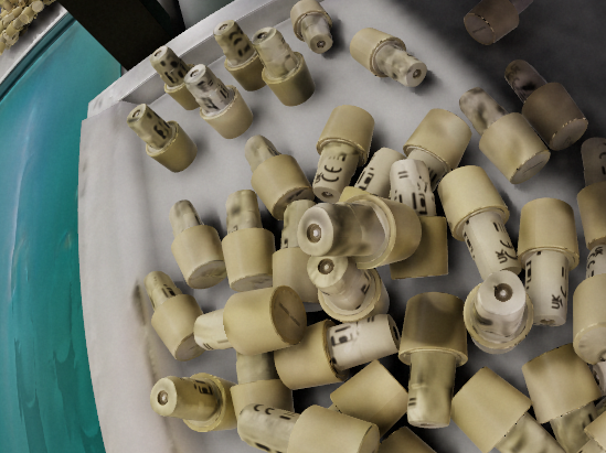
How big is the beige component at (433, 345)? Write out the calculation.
Real size ≈ 4.1 cm
Opposite edges: (433, 292), (433, 427)
Apparent size = 427 − 292 = 135 px
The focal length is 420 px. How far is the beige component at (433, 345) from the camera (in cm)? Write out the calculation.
Distance from the camera = focal length × real size / apparent size = 420 × 4.1 / 135 = 12.8 cm
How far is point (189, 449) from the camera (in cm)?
13.8
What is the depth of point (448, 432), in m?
0.128
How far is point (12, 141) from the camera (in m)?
0.346
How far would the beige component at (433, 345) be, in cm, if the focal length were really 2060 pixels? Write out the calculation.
Distance from the camera = focal length × real size / apparent size = 2060 × 4.1 / 135 = 62.6 cm
